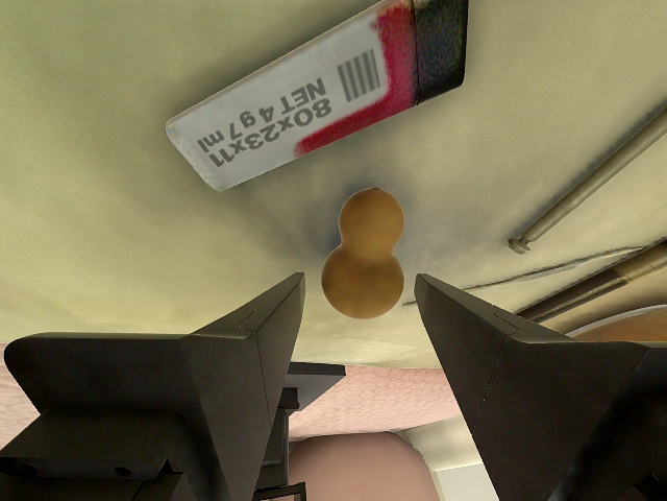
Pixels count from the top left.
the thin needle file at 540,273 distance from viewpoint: 144 millimeters
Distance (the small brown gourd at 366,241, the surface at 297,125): 40 millimeters
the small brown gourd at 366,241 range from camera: 78 millimeters
